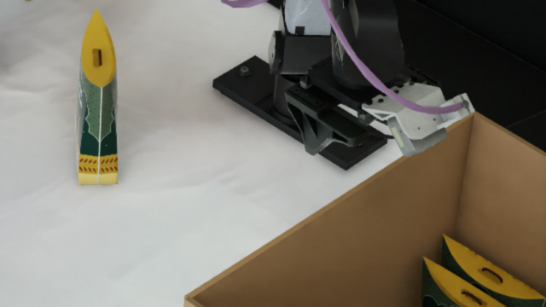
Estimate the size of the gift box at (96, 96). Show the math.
Real span: about 19.4 cm
Edges: (96, 8), (96, 185)
Span in pixels = 185 - 8 = 177 px
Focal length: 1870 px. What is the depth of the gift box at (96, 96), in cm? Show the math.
Distance from the camera = focal length * real span / span in pixels = 1870 * 19.4 / 177 = 205.0 cm
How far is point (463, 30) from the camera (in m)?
2.895
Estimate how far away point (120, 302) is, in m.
1.924
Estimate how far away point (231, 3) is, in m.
2.101
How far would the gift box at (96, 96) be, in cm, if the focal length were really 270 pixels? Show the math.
Distance from the camera = focal length * real span / span in pixels = 270 * 19.4 / 177 = 29.6 cm
